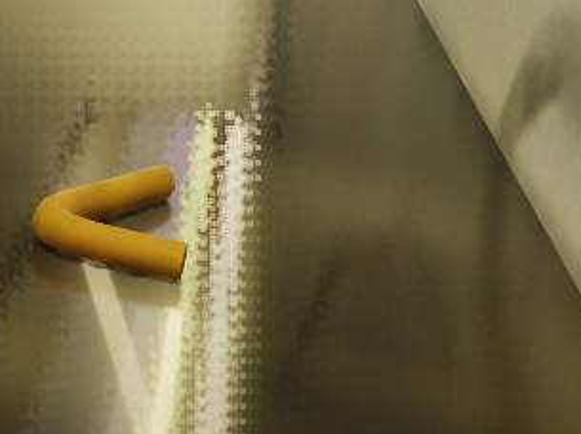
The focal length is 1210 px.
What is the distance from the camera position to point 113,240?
163 millimetres

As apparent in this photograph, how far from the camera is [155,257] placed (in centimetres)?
16.3

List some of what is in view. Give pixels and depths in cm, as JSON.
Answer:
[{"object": "bent orange tube", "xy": [73, 210], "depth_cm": 17.2}]

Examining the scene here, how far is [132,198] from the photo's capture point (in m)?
0.183

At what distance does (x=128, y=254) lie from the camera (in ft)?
0.534

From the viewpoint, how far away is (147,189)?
0.610 feet

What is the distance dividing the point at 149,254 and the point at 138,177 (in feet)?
0.084

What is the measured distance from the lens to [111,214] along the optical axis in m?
0.180

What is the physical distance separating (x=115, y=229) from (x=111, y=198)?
1.5 centimetres

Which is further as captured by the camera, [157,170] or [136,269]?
[157,170]

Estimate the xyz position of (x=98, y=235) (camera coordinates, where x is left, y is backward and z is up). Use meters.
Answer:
(0.026, -0.163, -0.002)

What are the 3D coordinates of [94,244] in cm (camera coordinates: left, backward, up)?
(2.7, -16.3, -0.4)

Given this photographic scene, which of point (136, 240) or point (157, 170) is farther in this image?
point (157, 170)

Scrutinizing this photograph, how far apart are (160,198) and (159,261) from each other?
0.029m

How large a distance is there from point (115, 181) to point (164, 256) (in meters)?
0.023

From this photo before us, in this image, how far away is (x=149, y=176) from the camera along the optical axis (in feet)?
0.615

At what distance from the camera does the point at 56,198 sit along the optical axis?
0.170m
